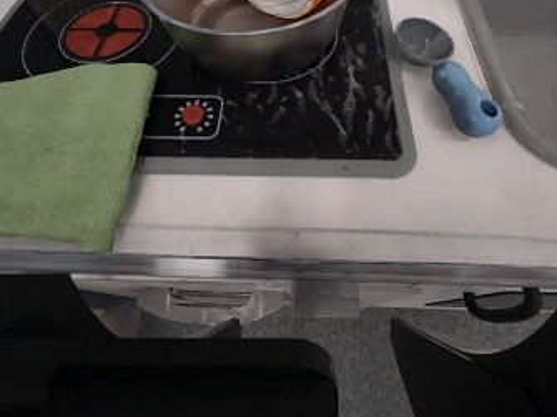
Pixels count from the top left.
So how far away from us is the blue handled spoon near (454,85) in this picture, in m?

roughly 0.150 m

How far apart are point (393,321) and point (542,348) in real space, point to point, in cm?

roughly 9.2 cm

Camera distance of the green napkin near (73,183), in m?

roughly 0.156 m

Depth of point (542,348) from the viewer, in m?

roughly 0.058 m

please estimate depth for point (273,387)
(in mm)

roughly 37 mm

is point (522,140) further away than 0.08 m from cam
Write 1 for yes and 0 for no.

1

